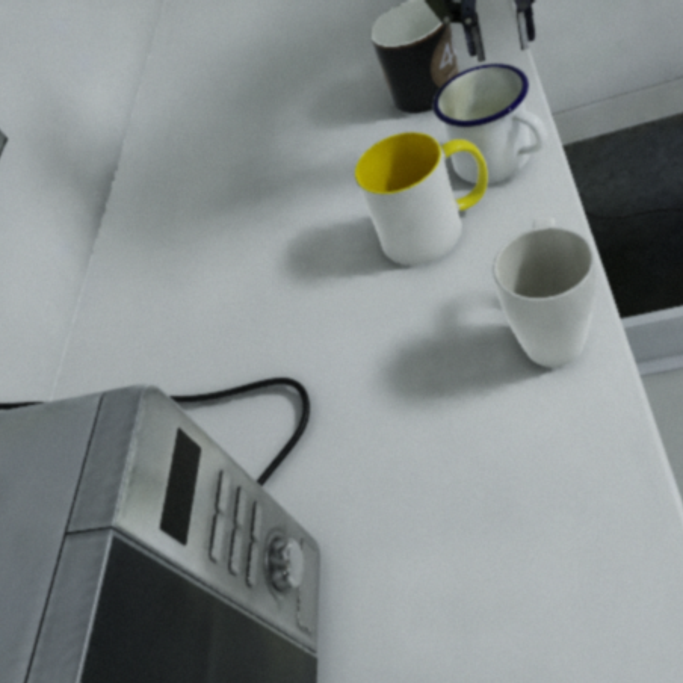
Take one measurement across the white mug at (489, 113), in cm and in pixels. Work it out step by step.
True span ≈ 11.3 cm
Edge pixels: (468, 69), (516, 171)
Apparent span = √((516 - 468)² + (171 - 69)²) = 113 px
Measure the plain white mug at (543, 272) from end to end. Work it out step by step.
True span ≈ 11.6 cm
Edge pixels: (543, 217), (543, 365)
Apparent span = 365 - 217 = 148 px
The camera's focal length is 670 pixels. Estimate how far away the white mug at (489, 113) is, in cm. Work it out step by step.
Depth = focal length × true span / apparent span = 670 × 11.3 / 113 = 67.0 cm
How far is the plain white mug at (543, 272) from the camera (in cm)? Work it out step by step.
Depth = focal length × true span / apparent span = 670 × 11.6 / 148 = 52.5 cm
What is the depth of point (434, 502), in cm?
51.8
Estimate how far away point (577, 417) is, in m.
0.519
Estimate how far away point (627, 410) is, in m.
0.509
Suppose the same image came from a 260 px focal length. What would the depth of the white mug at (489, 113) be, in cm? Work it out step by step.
Depth = focal length × true span / apparent span = 260 × 11.3 / 113 = 26.0 cm
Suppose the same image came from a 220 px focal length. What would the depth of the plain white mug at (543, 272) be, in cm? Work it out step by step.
Depth = focal length × true span / apparent span = 220 × 11.6 / 148 = 17.2 cm
